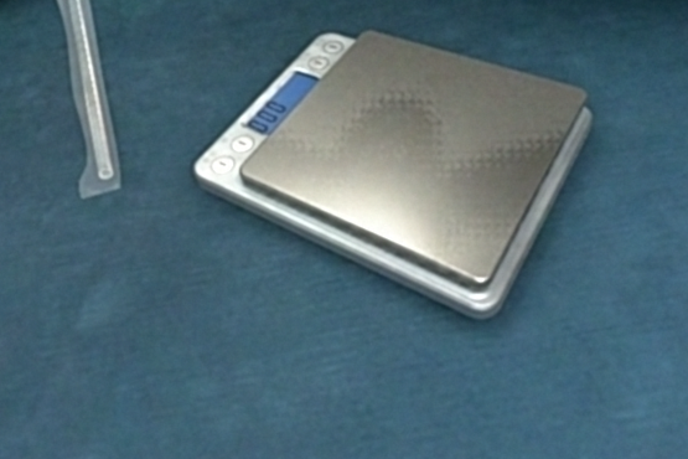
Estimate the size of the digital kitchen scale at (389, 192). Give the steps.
Real size ≈ 12.5 cm
Edge pixels: (274, 81), (547, 213)
Size in pixels = √((547 − 274)² + (213 − 81)²) = 303 px
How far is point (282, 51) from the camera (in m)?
0.310
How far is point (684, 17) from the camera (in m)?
0.287
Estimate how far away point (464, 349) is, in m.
0.193
